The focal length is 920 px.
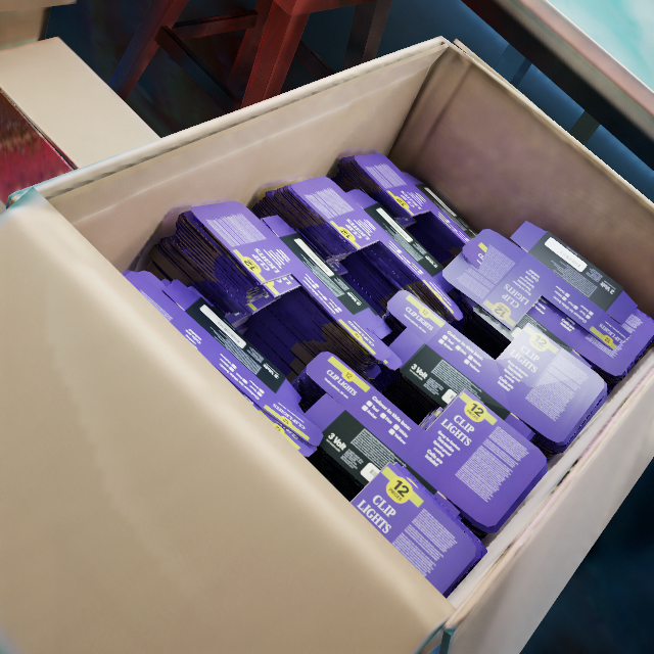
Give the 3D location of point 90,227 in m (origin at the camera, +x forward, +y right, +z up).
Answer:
(0.734, -0.189, 0.079)

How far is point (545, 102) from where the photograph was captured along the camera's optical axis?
2526 mm

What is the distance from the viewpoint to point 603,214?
3.301ft

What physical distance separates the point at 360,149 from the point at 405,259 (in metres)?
0.177

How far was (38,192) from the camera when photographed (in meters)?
0.629

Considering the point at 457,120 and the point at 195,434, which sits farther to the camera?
the point at 457,120

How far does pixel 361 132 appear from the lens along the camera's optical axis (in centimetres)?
102.9

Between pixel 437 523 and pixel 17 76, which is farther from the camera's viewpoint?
pixel 17 76

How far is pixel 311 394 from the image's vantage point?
2.657ft

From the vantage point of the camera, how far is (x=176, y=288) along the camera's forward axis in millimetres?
790

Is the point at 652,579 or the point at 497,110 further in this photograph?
the point at 652,579

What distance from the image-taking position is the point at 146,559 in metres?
0.550

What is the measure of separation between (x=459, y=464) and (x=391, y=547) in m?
0.234

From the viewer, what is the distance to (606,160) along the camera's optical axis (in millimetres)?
2449

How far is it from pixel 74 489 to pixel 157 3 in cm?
125.4

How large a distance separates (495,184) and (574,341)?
0.222 meters

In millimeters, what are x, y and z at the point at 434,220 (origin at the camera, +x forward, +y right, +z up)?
(1052, 123, 122)
